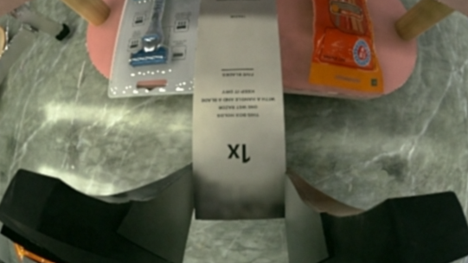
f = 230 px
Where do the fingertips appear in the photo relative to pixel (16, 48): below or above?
below
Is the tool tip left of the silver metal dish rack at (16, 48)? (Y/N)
N
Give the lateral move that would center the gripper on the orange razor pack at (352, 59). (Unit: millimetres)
right by 97 millimetres
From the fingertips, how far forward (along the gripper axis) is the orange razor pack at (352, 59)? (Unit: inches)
3.9 inches
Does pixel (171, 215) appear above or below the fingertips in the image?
below
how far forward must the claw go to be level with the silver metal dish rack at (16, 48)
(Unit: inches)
4.0 inches
